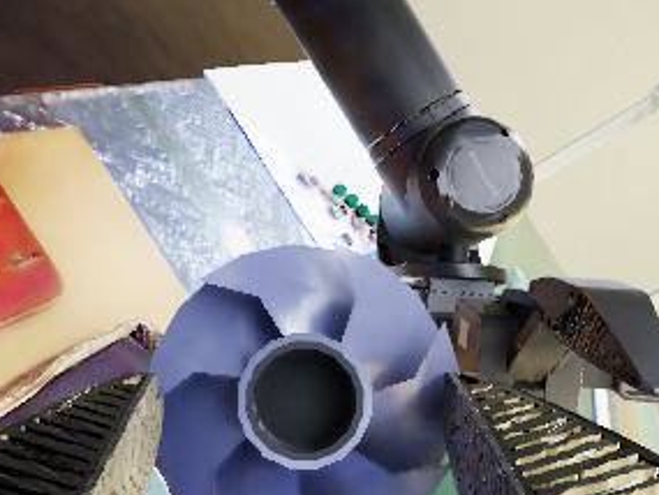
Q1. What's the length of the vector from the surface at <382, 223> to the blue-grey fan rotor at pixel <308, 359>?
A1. About 458mm

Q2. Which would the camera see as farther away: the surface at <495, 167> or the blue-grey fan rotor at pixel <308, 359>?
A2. The surface at <495, 167>

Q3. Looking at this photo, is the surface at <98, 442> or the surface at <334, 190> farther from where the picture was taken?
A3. The surface at <334, 190>

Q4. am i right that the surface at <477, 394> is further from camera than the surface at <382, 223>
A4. No

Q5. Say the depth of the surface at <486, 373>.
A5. About 405mm

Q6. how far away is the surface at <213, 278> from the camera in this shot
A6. About 146mm

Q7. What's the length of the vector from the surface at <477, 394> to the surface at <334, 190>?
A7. About 877mm

